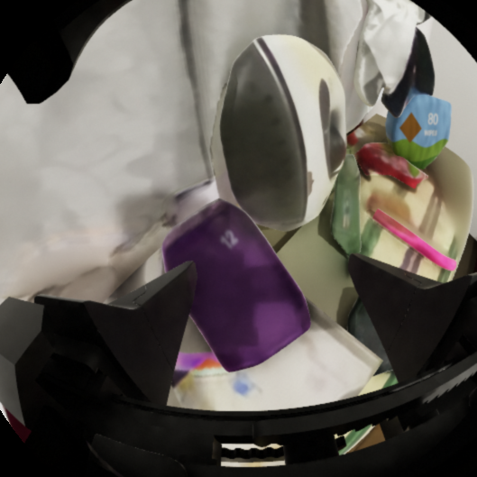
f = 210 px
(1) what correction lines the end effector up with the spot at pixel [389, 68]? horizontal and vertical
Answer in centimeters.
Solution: 16.2 right, then 19.6 up
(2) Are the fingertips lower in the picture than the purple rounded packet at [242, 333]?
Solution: no
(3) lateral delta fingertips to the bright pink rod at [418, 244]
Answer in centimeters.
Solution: 23.5 right
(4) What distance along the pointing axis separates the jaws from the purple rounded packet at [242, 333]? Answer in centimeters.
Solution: 0.7
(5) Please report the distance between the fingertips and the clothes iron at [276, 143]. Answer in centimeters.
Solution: 10.7
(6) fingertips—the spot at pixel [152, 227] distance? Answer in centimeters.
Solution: 15.2
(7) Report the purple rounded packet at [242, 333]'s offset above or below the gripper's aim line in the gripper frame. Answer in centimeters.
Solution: 5.7 down
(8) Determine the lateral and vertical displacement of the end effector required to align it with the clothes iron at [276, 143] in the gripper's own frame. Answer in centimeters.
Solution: 0.9 right, then 6.8 up
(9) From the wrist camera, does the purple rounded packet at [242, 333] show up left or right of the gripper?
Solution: left
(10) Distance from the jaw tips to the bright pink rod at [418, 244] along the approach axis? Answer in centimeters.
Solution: 12.8
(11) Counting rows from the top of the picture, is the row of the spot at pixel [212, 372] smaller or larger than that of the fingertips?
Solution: larger
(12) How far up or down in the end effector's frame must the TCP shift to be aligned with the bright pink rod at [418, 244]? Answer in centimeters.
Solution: 4.6 down
